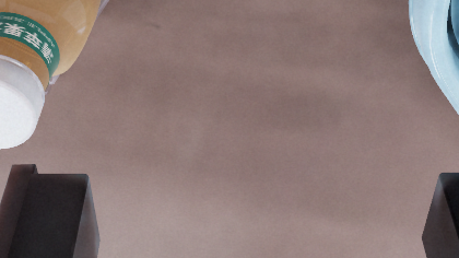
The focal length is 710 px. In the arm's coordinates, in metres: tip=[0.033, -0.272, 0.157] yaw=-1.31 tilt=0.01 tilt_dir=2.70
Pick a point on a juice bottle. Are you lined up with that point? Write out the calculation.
Juice bottle: pixel (16, 8)
Spot straight below the gripper: above the picture
Offset right in the picture ≈ -0.100 m
Offset up in the picture ≈ -0.060 m
Picture right, in the arm's axes = (cos(yaw), sin(yaw)) = (cos(-1.31), sin(-1.31)) = (0.258, -0.966)
Picture up, in the arm's axes = (-sin(yaw), cos(yaw)) = (0.966, 0.258)
Move = offset right × picture right + offset up × picture up = -0.100 × (0.258, -0.966) + (-0.060) × (0.966, 0.258) = (-0.084, 0.081) m
Target = tip + move = (0.033, -0.272) + (-0.084, 0.081) = (-0.051, -0.191) m
Distance to move = √((-0.084)² + 0.081²) = 0.117 m
Lined up (within 0.02 m)? 0.117 ≥ 0.02, so no
